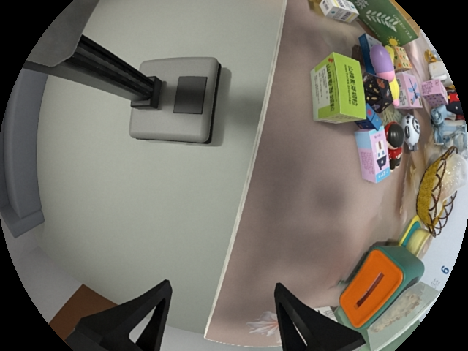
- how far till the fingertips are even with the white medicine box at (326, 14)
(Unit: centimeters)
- approx. 13.4 centimeters
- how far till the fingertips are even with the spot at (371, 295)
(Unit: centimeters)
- approx. 5.3 centimeters
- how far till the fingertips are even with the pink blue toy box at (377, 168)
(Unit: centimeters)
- approx. 10.4 centimeters
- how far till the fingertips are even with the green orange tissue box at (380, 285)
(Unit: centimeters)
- approx. 5.0 centimeters
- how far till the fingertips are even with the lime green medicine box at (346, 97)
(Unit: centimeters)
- approx. 7.2 centimeters
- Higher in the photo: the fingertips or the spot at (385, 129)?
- the spot at (385, 129)
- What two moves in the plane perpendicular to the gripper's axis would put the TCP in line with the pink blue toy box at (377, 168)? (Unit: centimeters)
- right by 23.5 centimeters / up by 7.7 centimeters
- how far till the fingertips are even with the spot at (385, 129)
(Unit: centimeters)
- approx. 11.5 centimeters
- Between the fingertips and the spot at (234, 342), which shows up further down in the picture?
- the spot at (234, 342)
